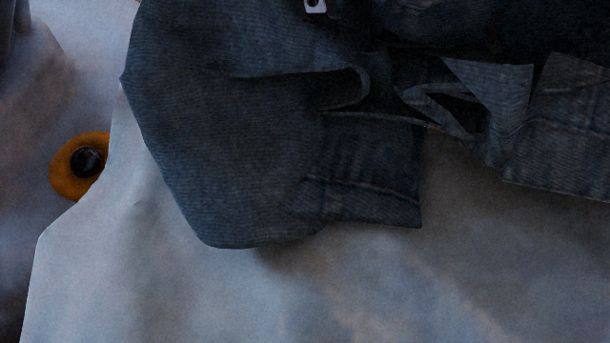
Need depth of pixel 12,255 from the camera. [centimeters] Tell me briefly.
Depth: 79.8cm.
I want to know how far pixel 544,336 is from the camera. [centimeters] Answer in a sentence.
It's roughly 35.9cm from the lens.
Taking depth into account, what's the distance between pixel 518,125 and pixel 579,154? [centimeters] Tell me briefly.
About 3.2cm, straight-line.
